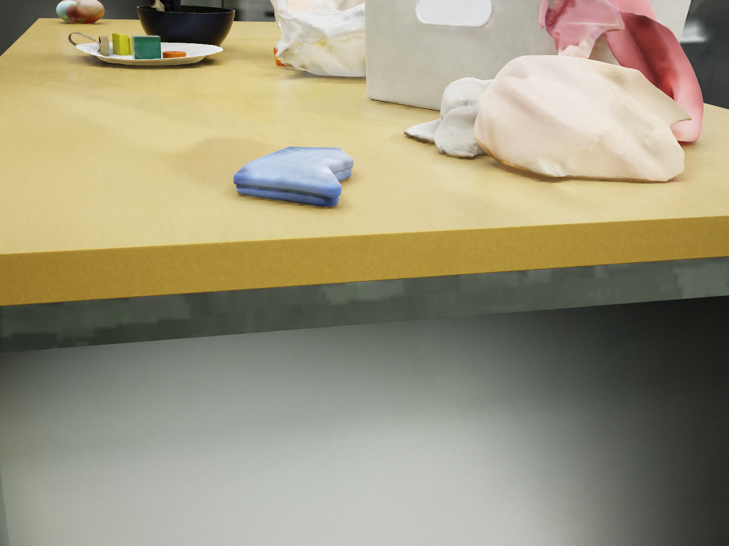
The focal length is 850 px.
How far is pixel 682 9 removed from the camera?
1.076 m

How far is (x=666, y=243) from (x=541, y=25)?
0.296 m

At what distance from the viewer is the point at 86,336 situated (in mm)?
530

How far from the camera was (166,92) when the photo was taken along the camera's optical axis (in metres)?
1.044

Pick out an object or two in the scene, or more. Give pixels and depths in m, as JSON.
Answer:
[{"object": "white plate", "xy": [195, 50], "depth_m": 1.405}, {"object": "blue cloth", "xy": [316, 166], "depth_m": 0.624}, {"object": "light pink cloth", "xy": [592, 116], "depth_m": 0.698}]

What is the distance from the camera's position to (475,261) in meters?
0.560

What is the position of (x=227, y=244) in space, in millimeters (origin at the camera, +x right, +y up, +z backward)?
(-82, 17, -509)

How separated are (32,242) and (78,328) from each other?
6.3 centimetres

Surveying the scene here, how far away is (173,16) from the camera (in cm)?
143.9

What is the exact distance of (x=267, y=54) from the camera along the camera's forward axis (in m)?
1.491

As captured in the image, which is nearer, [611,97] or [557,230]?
[557,230]

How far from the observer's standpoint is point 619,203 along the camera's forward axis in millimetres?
623

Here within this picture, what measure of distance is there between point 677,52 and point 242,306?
0.535 m

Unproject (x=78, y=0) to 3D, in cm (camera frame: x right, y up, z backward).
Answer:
(-65.0, 62.1, -193.8)

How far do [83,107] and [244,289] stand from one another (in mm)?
500

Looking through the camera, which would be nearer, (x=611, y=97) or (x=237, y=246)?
(x=237, y=246)

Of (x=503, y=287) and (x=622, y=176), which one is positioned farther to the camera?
(x=622, y=176)

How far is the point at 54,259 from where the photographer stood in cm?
48.4
